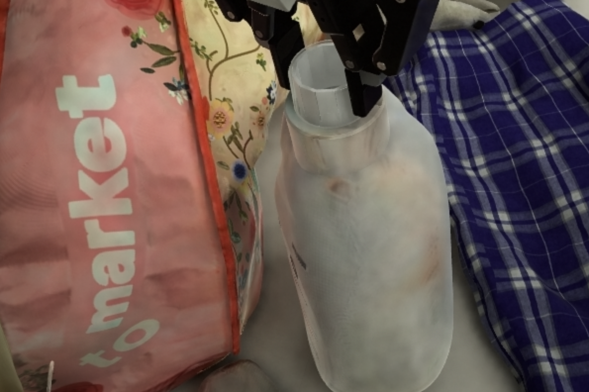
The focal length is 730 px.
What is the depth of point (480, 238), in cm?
62.0
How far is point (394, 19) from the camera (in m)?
0.312
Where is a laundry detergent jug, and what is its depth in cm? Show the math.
Location: (363, 249)
Edge pixels: (286, 250), (450, 241)
Size in pixels = √((450 - 286)² + (250 - 241)²) = 164 px
True size ≈ 10.3 cm
Depth = focal length · true size / size in pixels = 730 · 10.3 / 164 = 45.8 cm
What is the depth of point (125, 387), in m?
0.599
